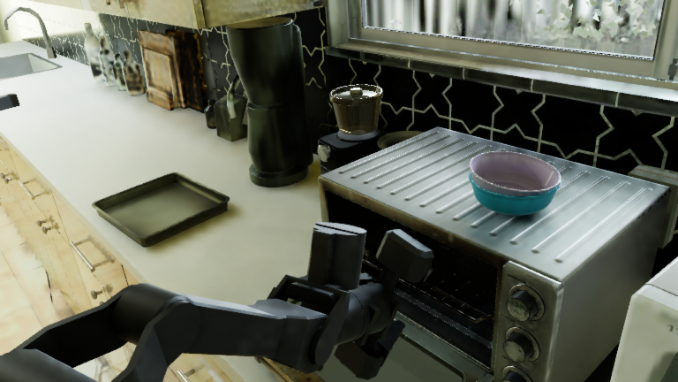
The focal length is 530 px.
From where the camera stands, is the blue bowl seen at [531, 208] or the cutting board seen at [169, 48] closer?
the blue bowl
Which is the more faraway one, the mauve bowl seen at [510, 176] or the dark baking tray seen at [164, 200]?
the dark baking tray
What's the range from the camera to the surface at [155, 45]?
approximately 214.0 cm
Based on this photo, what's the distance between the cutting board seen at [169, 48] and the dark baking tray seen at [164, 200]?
approximately 89.8 cm
